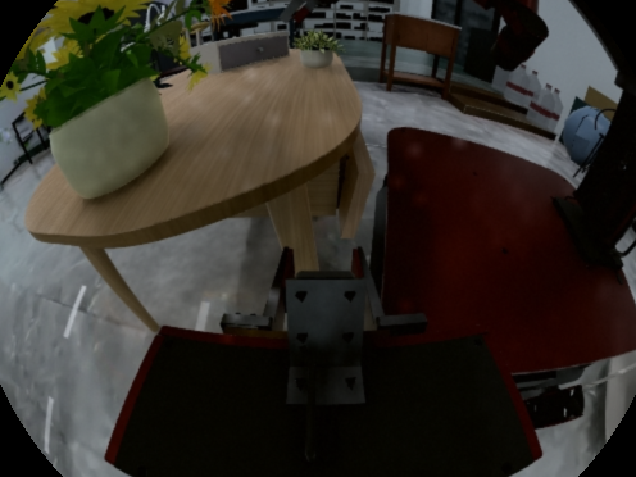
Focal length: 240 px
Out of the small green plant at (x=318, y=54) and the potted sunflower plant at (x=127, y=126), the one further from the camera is the small green plant.
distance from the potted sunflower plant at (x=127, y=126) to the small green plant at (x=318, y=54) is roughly 39.3 centimeters
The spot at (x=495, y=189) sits 36.6 centimeters from the camera.
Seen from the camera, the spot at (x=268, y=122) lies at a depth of 20.9 centimeters.
